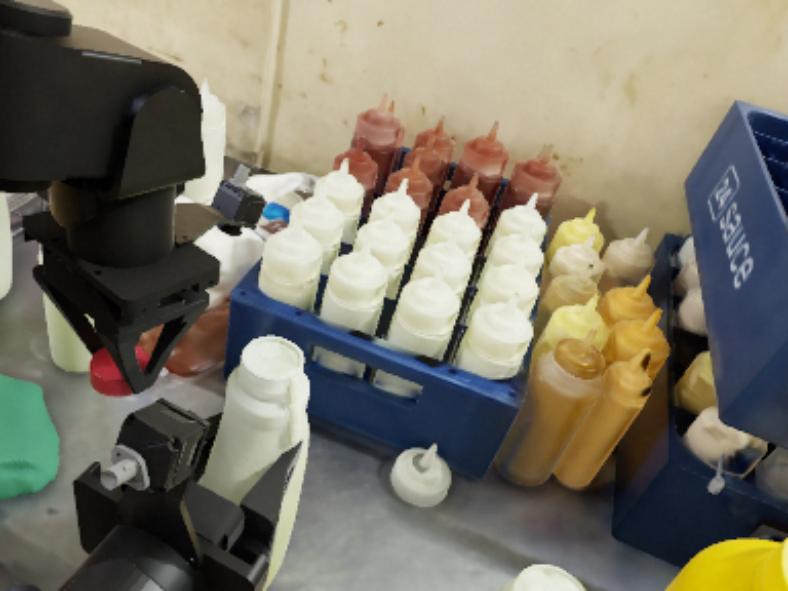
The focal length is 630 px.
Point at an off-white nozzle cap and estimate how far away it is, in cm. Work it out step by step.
Location: (413, 464)
Edge pixels: (391, 476), (451, 476)
Size in the image = 451 - 391 = 60 px
True size ≈ 5.7 cm
Depth = focal length * true size / size in the image = 630 * 5.7 / 60 = 59.9 cm
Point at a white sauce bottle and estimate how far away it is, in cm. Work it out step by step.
Location: (358, 308)
Edge pixels: (346, 326), (369, 240)
Size in the image = sqrt((369 - 346)^2 + (326 - 240)^2) = 89 px
True size ≈ 8.5 cm
Depth = focal length * true size / size in the image = 630 * 8.5 / 89 = 60.2 cm
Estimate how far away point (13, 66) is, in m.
0.242
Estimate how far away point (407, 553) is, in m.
0.539
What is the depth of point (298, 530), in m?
0.536
